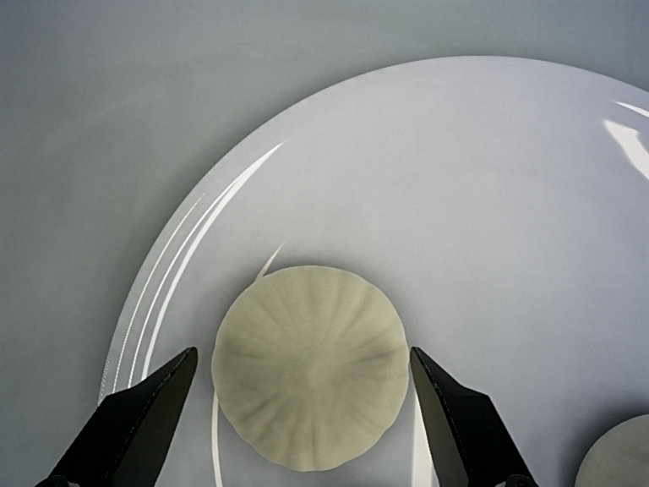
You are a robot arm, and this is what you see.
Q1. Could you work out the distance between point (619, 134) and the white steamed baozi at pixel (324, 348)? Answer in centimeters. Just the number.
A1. 16.7

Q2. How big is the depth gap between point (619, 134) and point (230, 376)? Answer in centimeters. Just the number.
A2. 4.6

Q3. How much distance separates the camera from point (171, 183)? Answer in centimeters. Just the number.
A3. 20.7

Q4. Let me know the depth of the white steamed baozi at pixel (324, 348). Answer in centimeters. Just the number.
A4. 13.6

